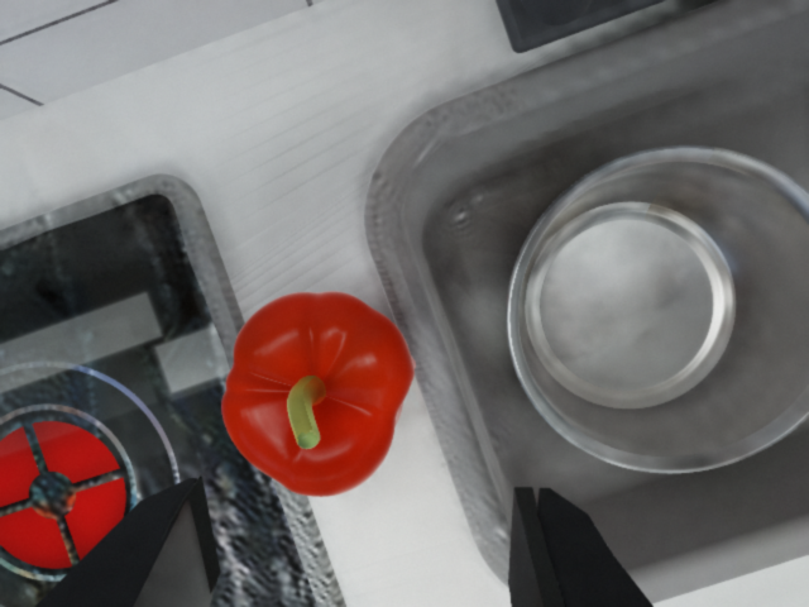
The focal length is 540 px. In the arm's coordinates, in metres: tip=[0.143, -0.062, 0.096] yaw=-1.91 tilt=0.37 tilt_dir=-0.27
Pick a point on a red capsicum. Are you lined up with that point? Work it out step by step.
Red capsicum: pixel (304, 367)
Going straight down, the gripper lands at: (381, 461)
Gap right in the image: about -0.019 m
Gap up in the image: about 0.023 m
Image right, in the arm's axes = (cos(yaw), sin(yaw)) = (cos(-1.91), sin(-1.91)) = (-0.333, -0.943)
Image up, in the arm's axes = (-sin(yaw), cos(yaw)) = (0.943, -0.333)
Move = gap right * image right + gap up * image up = -0.019 * (-0.333, -0.943) + 0.023 * (0.943, -0.333) = (0.028, 0.010) m
New position = tip + move = (0.143, -0.062) + (0.028, 0.010) = (0.171, -0.052) m
Distance to move = sqrt(0.028^2 + 0.010^2) = 0.030 m
Lined up (within 0.02 m)? 0.030 >= 0.02, so no
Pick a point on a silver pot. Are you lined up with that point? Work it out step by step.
Silver pot: pixel (668, 358)
Going straight down, the gripper lands at: (381, 461)
Gap right in the image: about 0.118 m
Gap up in the image: about 0.012 m
Image right, in the arm's axes = (cos(yaw), sin(yaw)) = (cos(-1.91), sin(-1.91)) = (-0.333, -0.943)
Image up, in the arm's axes = (-sin(yaw), cos(yaw)) = (0.943, -0.333)
Move = gap right * image right + gap up * image up = 0.118 * (-0.333, -0.943) + 0.012 * (0.943, -0.333) = (-0.028, -0.115) m
New position = tip + move = (0.143, -0.062) + (-0.028, -0.115) = (0.115, -0.177) m
Distance to move = sqrt((-0.028)^2 + (-0.115)^2) = 0.118 m
Lined up (within 0.02 m)? 0.118 >= 0.02, so no
